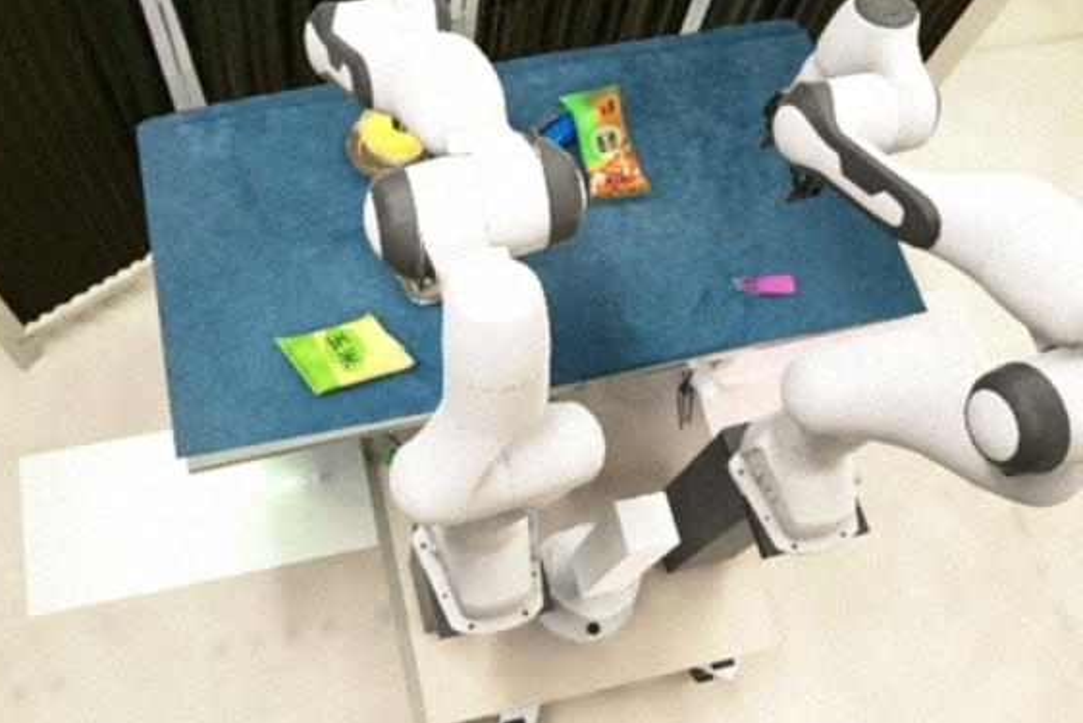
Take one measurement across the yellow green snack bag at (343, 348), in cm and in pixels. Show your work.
Real span: about 9.8 cm
Edges: (337, 325), (354, 383)
Span in pixels = sqrt((354 - 337)^2 + (383 - 325)^2) = 60 px
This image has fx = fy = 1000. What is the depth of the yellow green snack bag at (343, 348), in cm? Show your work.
Depth = focal length * real span / span in pixels = 1000 * 9.8 / 60 = 163.3 cm
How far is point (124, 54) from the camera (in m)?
1.75
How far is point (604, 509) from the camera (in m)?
2.06
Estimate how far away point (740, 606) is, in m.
2.00
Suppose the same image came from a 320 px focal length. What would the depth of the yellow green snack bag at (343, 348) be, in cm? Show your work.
Depth = focal length * real span / span in pixels = 320 * 9.8 / 60 = 52.3 cm
